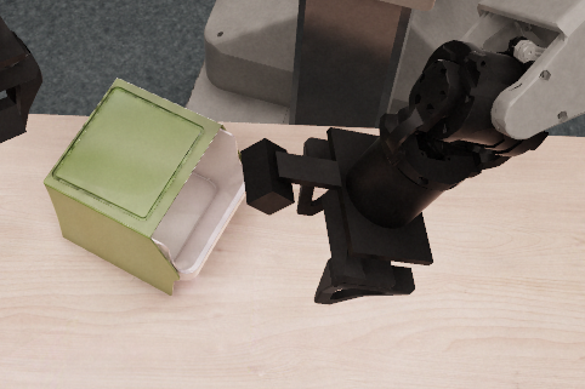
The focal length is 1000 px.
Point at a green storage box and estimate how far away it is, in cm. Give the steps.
Location: (143, 215)
Edge pixels: (73, 139), (224, 229)
Size in the image = sqrt((224 - 73)^2 + (229 - 139)^2) = 176 px
Physical size: about 17.5 cm
Depth = focal length * physical size / size in the image = 1000 * 17.5 / 176 = 99.4 cm
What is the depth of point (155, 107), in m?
1.009
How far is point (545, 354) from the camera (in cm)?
100.9
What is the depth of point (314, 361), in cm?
100.8
